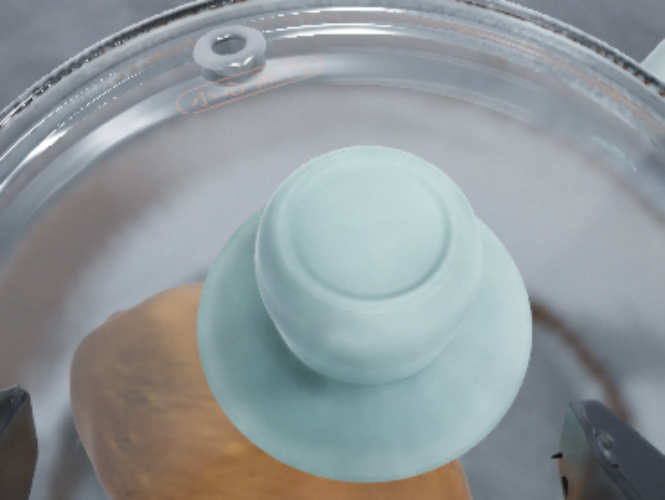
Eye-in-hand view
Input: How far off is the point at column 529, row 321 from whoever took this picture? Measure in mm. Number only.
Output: 168
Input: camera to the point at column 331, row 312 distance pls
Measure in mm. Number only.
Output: 140
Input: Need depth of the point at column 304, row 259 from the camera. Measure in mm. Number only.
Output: 144
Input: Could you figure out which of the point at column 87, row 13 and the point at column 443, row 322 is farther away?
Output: point at column 87, row 13
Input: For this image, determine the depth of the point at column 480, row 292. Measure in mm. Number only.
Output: 167
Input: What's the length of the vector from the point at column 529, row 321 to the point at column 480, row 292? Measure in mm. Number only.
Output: 9
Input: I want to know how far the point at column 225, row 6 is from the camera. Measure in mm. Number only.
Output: 215
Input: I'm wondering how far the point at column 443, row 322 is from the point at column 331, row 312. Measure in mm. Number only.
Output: 15
